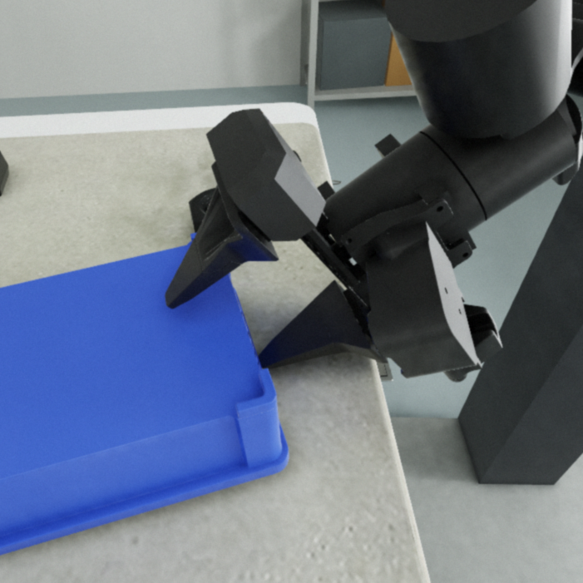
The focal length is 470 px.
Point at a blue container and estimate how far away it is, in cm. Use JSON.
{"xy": [88, 363], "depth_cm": 25.0}
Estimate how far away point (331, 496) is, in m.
0.25
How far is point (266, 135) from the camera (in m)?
0.20
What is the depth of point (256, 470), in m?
0.25
